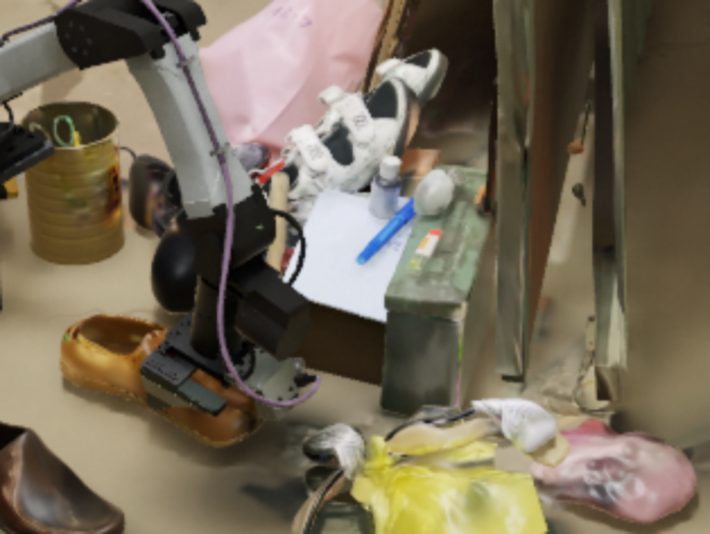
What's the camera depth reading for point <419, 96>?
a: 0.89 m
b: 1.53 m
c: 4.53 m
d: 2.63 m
d
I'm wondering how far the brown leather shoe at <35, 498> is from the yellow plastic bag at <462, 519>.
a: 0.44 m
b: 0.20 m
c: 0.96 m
a
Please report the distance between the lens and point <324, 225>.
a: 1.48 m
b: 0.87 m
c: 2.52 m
c
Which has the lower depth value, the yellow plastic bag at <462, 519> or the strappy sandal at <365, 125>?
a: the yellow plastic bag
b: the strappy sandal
a
